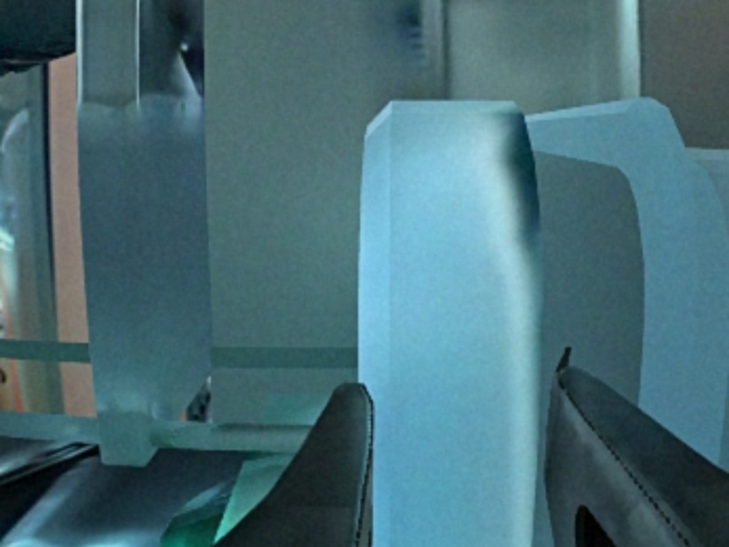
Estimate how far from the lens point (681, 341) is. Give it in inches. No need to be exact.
4
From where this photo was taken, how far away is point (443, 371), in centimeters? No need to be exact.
10
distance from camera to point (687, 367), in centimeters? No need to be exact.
11
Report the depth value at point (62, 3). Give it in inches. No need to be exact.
23
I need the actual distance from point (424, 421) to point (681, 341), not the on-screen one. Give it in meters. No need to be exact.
0.04
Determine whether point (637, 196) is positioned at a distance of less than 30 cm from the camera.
yes
